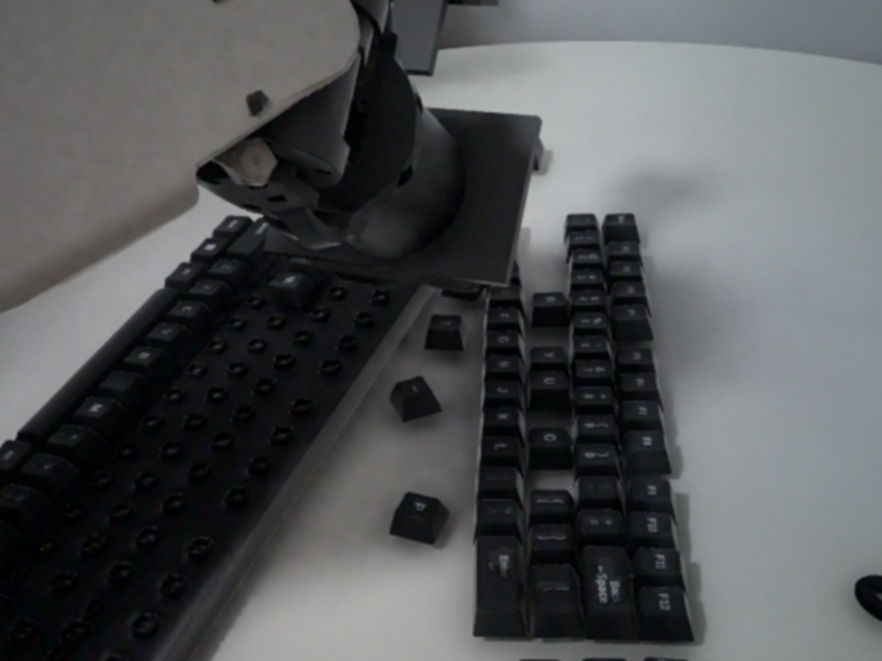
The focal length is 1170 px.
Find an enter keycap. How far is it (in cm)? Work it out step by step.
Pixel: (500, 594)
Endpoints: (472, 586), (524, 586)
Size in the image = 524 - 472 = 52 px
Physical size ≈ 1.8 cm
Distance = focal length · physical size / size in the image = 1170 · 1.8 / 52 = 40.5 cm
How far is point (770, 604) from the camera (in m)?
0.403
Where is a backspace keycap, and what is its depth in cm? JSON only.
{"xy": [605, 603], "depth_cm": 39.3}
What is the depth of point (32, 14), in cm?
28.0
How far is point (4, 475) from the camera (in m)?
0.468
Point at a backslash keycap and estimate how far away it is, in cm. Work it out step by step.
Pixel: (551, 621)
Endpoints: (551, 564), (559, 637)
Size in the image = √((559 - 551)² + (637 - 564)²) = 73 px
Physical size ≈ 2.6 cm
Distance = focal length · physical size / size in the image = 1170 · 2.6 / 73 = 41.7 cm
